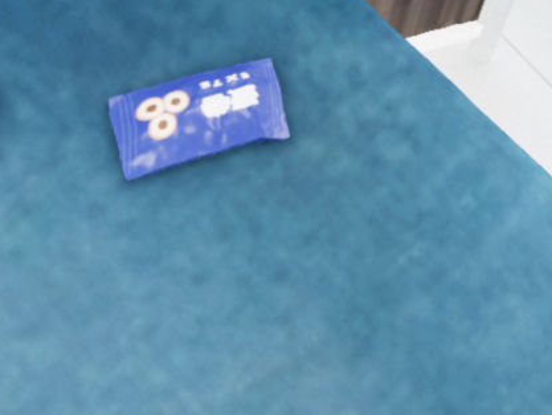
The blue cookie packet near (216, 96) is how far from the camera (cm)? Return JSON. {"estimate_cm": 93.5}
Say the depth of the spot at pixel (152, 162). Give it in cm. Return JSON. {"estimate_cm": 92.4}
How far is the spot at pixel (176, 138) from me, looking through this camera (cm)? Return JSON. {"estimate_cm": 92.5}
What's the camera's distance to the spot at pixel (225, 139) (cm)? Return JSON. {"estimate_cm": 93.0}
